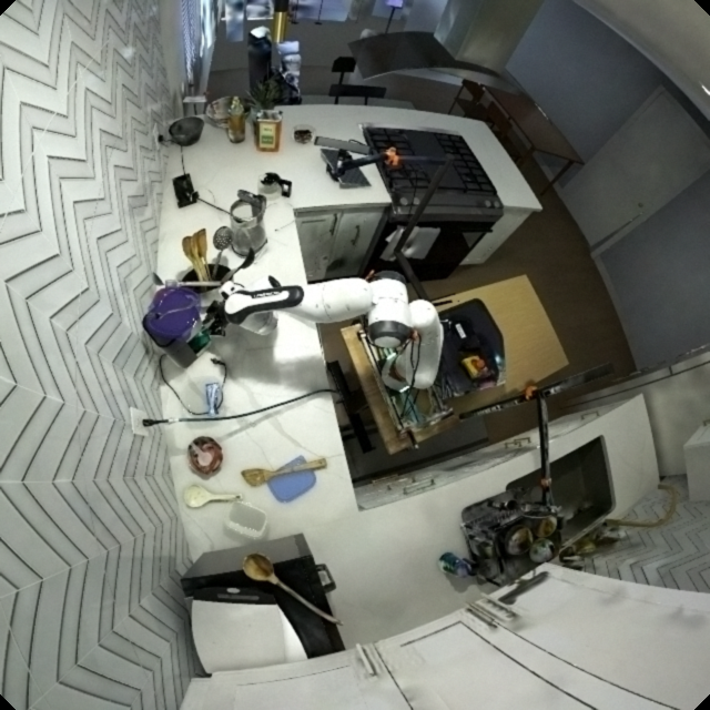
(1) Estimate the true distance between the cream ladle at (191, 495) and the cabinet door at (351, 227).
A) 75.8 centimetres B) 37.8 centimetres C) 152.1 centimetres D) 18.9 centimetres
Solution: C)
(2) Estimate the true distance between the clear food container at (240, 518) and the point at (448, 518).
A) 117.4 centimetres B) 78.4 centimetres C) 175.9 centimetres
Solution: B)
(3) Estimate the true distance between the point at (122, 235) and the point at (310, 253).
A) 119.5 centimetres B) 63.9 centimetres
Solution: A)
(4) Estimate the true distance between the black microwave at (310, 628) and the purple lid at (181, 328).
A) 146.4 centimetres B) 94.5 centimetres
Solution: B)
